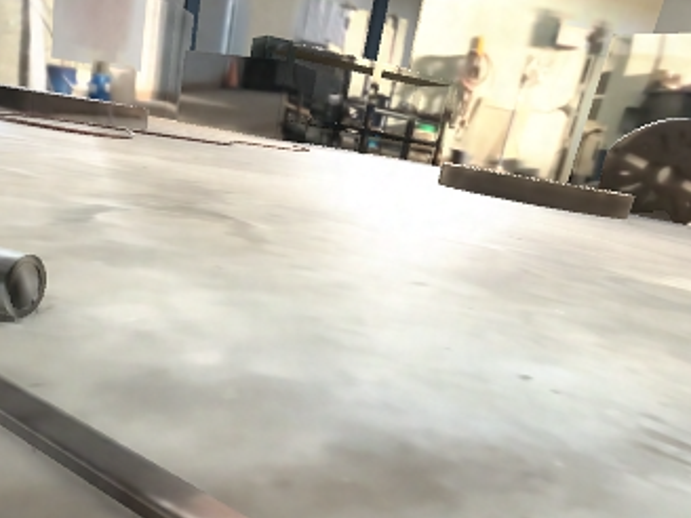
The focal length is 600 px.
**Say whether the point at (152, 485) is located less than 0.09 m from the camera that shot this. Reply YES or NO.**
NO.

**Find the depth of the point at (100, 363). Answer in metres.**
0.247 m.

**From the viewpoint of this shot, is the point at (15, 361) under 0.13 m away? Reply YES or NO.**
NO.

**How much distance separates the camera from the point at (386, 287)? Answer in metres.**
0.505 m.

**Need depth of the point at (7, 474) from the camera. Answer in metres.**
0.159 m.

